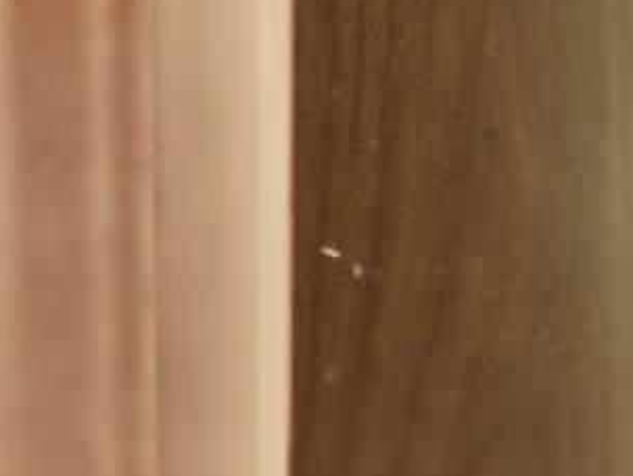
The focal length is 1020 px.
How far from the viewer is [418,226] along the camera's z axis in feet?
0.846

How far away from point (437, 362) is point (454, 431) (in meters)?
0.019

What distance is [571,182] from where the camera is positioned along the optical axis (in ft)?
0.824

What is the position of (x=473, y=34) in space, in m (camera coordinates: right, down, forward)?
(0.037, -0.049, 0.248)

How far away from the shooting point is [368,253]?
0.261 meters

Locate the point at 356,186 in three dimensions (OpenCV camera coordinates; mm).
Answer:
(10, -13, 258)

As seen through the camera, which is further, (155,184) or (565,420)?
(565,420)

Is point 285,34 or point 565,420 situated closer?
point 285,34

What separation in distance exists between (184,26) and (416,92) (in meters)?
0.211

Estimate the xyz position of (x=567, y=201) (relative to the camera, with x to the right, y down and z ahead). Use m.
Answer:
(0.060, -0.009, 0.252)

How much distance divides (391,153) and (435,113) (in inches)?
0.56

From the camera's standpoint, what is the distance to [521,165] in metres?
0.252

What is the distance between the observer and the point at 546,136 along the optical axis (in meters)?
0.250

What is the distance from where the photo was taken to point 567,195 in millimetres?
252

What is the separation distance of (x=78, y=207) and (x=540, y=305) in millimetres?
156

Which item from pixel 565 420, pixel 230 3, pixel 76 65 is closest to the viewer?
pixel 230 3

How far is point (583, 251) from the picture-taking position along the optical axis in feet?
0.832

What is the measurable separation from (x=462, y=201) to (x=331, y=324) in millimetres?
46

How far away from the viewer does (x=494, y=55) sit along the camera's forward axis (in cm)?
24.8

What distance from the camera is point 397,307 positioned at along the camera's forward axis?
10.32 inches

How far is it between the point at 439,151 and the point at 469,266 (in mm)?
30

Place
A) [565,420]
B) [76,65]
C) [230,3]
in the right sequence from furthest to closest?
[565,420], [76,65], [230,3]

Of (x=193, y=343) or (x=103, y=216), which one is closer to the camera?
(x=193, y=343)
